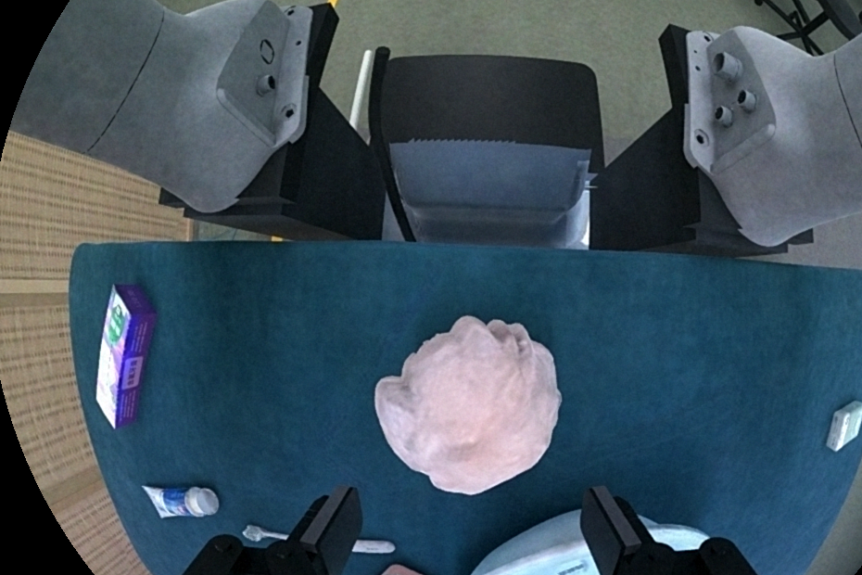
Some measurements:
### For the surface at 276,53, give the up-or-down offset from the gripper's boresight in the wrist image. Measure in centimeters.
Up: 28.1 cm.

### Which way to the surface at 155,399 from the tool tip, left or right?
Left.

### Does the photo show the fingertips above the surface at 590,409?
No.

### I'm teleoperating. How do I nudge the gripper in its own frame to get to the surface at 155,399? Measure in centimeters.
Left: 38.1 cm; down: 5.9 cm; forward: 14.3 cm.

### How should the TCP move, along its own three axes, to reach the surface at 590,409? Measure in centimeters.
Right: 9.5 cm; down: 1.8 cm; forward: 13.6 cm.

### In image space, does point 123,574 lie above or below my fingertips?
Below.

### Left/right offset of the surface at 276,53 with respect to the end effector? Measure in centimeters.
Left: 17.0 cm.

